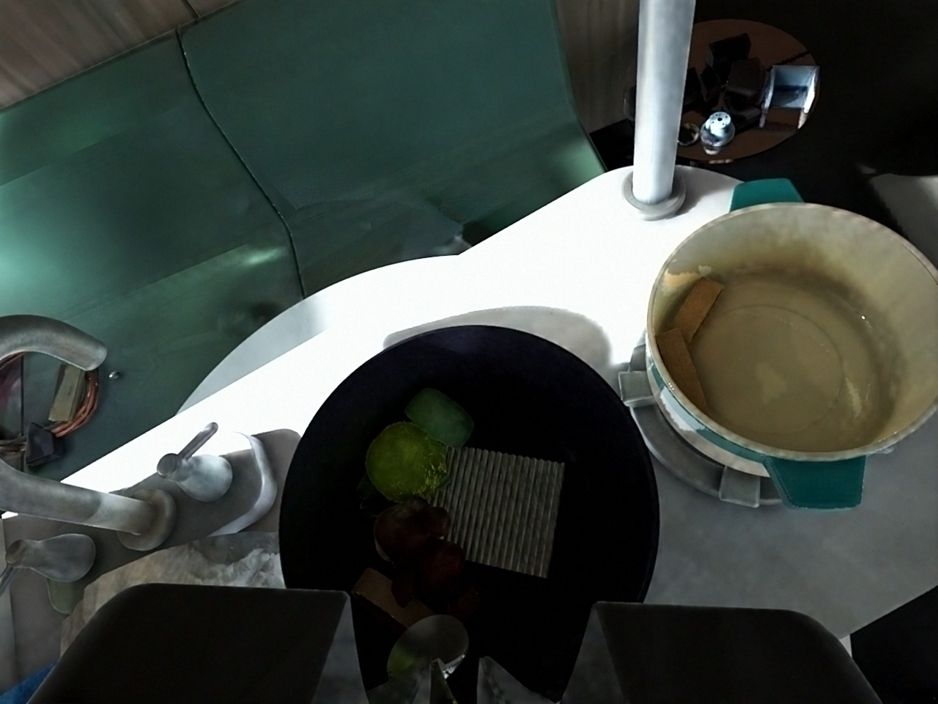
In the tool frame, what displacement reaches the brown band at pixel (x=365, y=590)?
The fingertips will meet the brown band at pixel (x=365, y=590) after a gripper-frame move of 4.5 cm left, 7.9 cm down and 10.5 cm forward.

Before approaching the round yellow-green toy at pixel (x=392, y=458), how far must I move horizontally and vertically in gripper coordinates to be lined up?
Aligning the claw with the round yellow-green toy at pixel (x=392, y=458) in the tool frame takes 3.6 cm left and 3.5 cm down.

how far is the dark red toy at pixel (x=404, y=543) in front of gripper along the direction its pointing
For the fingertips to be even with the dark red toy at pixel (x=404, y=543), the arm must advance 11.5 cm.

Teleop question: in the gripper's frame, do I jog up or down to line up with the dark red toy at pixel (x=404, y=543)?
In the gripper's frame, pointing straight at the dark red toy at pixel (x=404, y=543) requires the gripper to move down.

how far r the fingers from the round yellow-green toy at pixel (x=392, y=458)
The separation between the fingertips and the round yellow-green toy at pixel (x=392, y=458) measures 15.7 cm.

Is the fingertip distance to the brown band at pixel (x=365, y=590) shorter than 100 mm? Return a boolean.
False

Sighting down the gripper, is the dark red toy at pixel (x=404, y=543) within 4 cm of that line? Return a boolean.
False

